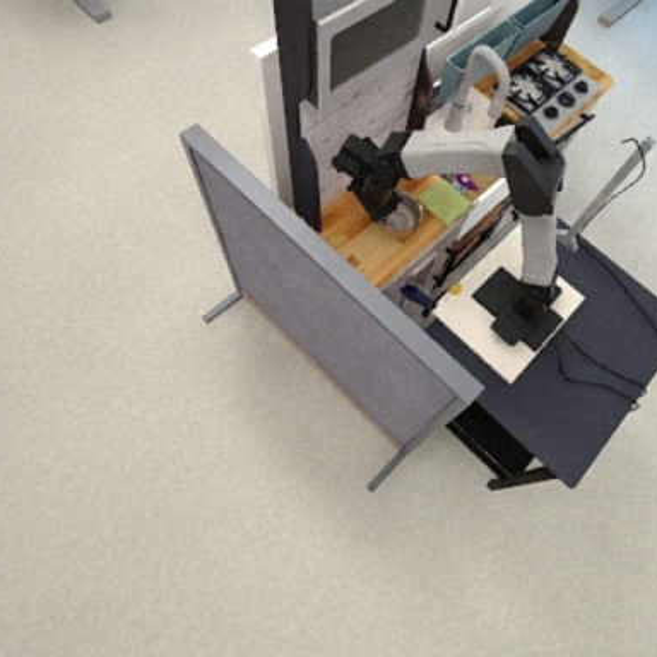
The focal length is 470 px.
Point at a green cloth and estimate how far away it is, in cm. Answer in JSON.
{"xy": [438, 195], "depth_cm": 116.6}
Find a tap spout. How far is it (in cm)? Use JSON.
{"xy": [500, 94], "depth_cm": 106.2}
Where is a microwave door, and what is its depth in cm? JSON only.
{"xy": [384, 29], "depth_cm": 75.6}
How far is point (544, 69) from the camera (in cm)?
138.6
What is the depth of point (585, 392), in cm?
103.3
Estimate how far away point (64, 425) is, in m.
1.348
